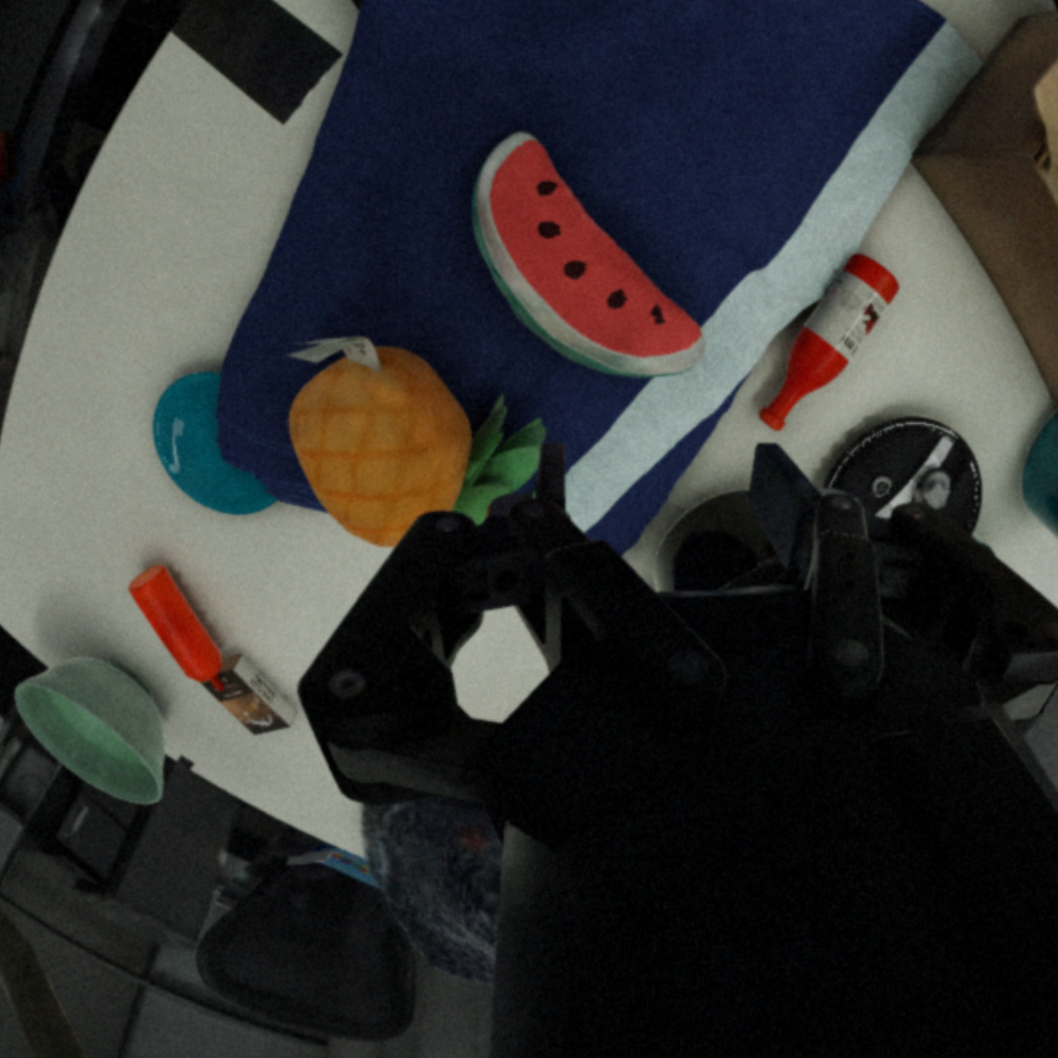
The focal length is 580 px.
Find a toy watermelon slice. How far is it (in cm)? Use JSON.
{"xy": [586, 321], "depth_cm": 24.7}
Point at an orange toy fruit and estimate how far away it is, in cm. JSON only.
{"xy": [402, 431], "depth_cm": 23.9}
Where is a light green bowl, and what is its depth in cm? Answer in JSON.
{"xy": [57, 701], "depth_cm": 38.4}
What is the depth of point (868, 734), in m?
0.043
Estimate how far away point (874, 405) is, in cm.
32.8
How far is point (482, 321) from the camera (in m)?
0.291
